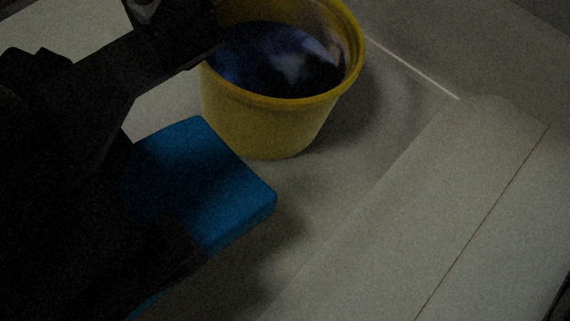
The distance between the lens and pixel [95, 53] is 0.230 meters.
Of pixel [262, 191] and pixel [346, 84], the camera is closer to pixel [262, 191].
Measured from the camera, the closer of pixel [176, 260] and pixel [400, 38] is pixel [176, 260].
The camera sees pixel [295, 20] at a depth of 0.451 meters.
